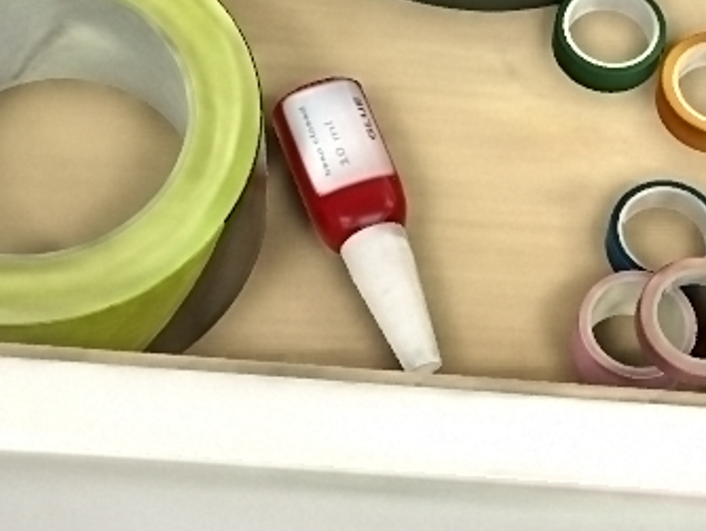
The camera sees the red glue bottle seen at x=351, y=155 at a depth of 496 millimetres.
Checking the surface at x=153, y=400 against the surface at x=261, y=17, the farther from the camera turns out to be the surface at x=261, y=17.
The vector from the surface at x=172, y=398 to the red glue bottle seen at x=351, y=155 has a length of 135 millimetres.
